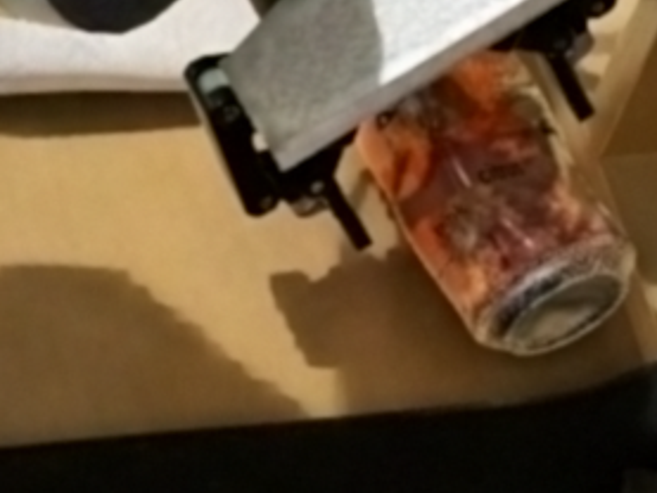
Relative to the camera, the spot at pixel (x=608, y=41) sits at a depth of 1.54 m.
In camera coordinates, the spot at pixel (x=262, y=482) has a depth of 1.42 m.
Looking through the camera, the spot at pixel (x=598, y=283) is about 1.46 m away.
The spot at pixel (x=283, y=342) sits 1.46 m from the camera.
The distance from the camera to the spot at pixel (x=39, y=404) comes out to 1.42 m.
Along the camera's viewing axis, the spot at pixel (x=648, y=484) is 1.42 m out.
